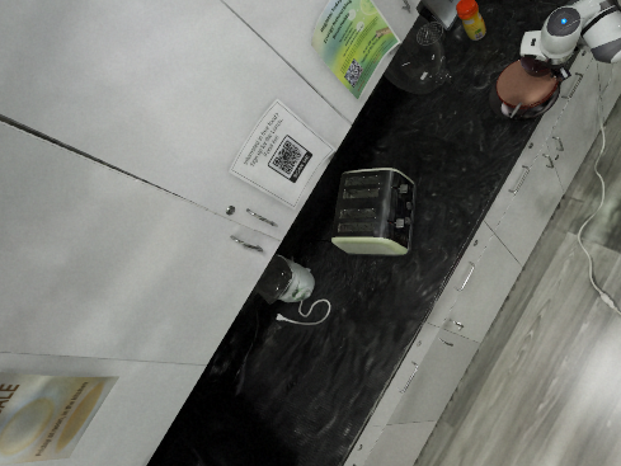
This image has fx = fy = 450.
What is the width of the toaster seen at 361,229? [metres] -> 0.27
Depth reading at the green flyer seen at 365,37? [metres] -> 1.21
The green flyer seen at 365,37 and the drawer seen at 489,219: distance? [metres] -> 0.78
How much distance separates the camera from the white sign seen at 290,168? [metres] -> 1.19
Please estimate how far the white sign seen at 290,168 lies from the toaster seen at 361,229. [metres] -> 0.49
